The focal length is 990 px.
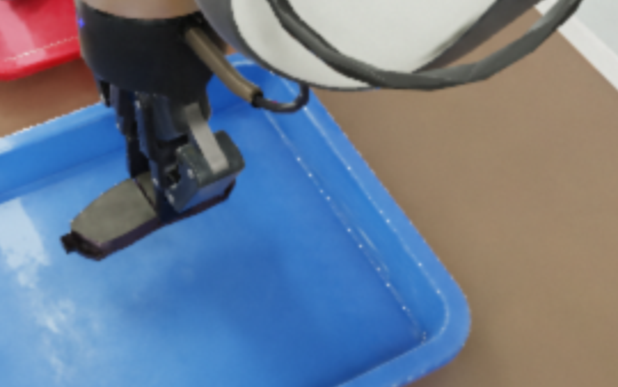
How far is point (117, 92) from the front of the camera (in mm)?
514

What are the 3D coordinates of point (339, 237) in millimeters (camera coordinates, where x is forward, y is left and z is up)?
(652, -20, -28)

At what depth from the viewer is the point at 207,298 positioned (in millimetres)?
616

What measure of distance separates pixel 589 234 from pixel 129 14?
1.266 ft

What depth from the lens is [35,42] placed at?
72.5cm

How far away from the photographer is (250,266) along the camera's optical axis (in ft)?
2.074

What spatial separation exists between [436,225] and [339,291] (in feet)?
0.285

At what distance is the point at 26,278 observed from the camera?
61.0 cm

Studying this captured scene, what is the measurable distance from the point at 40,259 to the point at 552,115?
0.378 m

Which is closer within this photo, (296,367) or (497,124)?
(296,367)

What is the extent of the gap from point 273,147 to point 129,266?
0.446 ft

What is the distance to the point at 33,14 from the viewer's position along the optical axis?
74.1 centimetres

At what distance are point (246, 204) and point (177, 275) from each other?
71 millimetres

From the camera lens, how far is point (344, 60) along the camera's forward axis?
0.246 m

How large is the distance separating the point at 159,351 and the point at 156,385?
0.022 metres

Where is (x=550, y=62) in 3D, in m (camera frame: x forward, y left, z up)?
(0.767, -0.181, 0.099)

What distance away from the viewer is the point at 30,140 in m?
0.634

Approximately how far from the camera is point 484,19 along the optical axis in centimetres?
28.8

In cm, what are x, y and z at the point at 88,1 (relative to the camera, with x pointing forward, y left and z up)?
(41.3, 9.4, 8.2)
